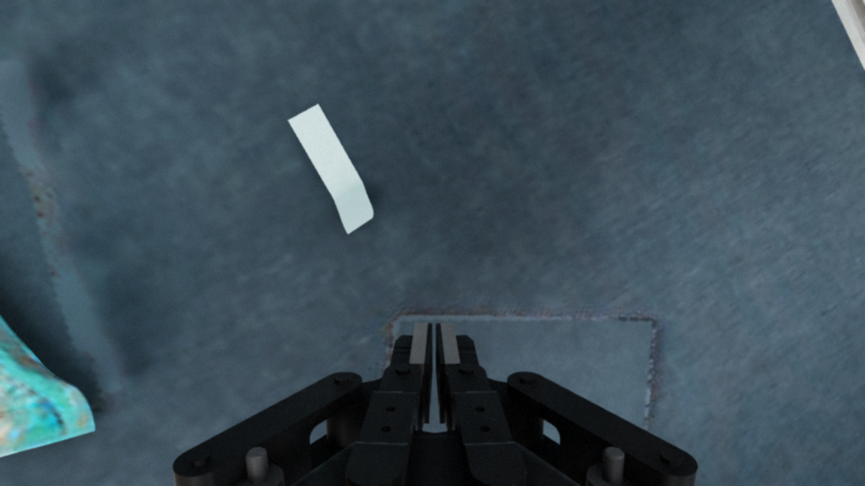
Camera distance of the surface at <26, 383>? No need to be exact. 0.30 m
In the tool frame, what is the left/right and up/down move toward the surface at <26, 383>? No need to be exact. 0.21 m left, then 0.05 m down
Check whether the surface at <2, 328> lies right of the TCP. (Y/N) N
Which way is the surface at <31, 413> from the gripper, left or right? left
Advance the TCP 0.04 m along its approach direction: would it remain short of the surface at <31, 413>? (Y/N) Y
To aim straight at the surface at <31, 413>, how far up or down in the gripper's own frame should the gripper travel? No need to be exact. 0.07 m down
